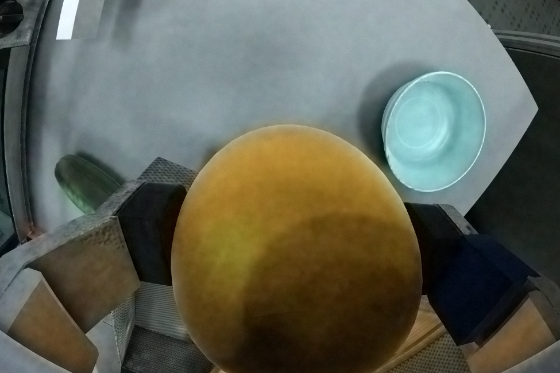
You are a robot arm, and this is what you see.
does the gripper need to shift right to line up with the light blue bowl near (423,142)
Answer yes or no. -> Yes
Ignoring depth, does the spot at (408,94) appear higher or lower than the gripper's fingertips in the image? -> Higher
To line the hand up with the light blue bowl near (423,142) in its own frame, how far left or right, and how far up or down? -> 6.4 in right, then 1.6 in down
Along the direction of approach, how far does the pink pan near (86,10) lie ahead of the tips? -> 5.2 in
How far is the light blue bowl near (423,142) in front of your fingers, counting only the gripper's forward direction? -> 8.3 in
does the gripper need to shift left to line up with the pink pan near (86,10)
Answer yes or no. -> Yes
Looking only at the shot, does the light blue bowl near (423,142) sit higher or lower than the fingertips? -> Higher
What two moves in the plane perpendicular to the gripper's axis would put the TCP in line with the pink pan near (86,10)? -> 6.3 in left, then 4.3 in up
